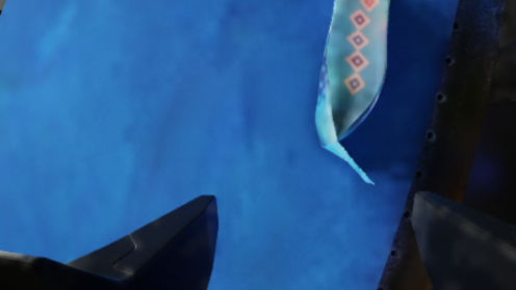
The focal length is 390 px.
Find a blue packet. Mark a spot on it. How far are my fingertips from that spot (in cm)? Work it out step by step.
Where the fingertips would meet: pixel (317, 212), depth ≈ 11.0 cm
Blue packet: pixel (351, 43), depth ≈ 20.5 cm
Ahead = object depth − fingertip depth = 20.5 − 11.0 = 9.5 cm
Right of the fingertips ≈ 2.5 cm
Down from the fingertips ≈ -7.3 cm
Total distance = √(ahead² + right² + down²) = √(9.5² + 2.5² + (-7.3)²) = 12.2 cm
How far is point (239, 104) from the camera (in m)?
0.274
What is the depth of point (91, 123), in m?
0.274
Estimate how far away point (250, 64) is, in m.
0.276
